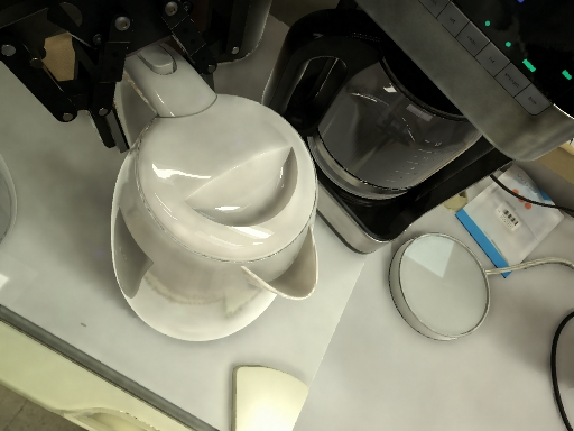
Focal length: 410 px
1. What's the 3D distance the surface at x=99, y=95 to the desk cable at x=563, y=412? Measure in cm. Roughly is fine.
74
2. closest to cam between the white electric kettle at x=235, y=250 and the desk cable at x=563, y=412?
white electric kettle
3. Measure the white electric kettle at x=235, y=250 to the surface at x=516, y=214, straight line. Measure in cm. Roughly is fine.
67
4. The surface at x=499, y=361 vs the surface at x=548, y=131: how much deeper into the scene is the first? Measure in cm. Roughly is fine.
38
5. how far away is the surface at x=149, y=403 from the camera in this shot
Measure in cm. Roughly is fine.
37
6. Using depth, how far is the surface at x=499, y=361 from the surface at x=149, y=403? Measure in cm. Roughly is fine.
52
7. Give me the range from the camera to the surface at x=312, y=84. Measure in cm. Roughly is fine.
44
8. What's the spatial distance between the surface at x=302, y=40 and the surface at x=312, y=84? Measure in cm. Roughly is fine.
14
